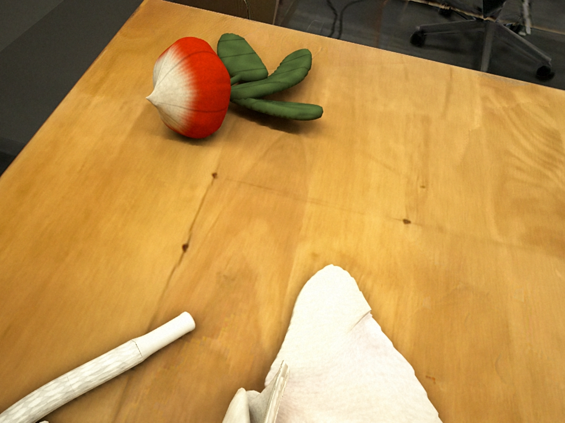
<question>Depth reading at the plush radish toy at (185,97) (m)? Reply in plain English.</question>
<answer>0.313 m or so.</answer>
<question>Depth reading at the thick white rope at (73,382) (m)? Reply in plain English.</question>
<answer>0.226 m or so.</answer>
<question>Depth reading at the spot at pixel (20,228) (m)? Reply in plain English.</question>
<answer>0.290 m or so.</answer>
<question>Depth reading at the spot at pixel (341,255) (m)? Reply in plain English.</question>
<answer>0.310 m or so.</answer>
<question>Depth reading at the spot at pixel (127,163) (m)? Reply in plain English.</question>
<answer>0.335 m or so.</answer>
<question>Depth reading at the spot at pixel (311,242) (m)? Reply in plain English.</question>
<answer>0.313 m or so.</answer>
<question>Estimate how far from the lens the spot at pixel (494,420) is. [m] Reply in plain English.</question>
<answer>Depth: 0.255 m.</answer>
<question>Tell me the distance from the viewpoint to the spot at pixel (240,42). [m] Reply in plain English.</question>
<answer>About 0.427 m from the camera.</answer>
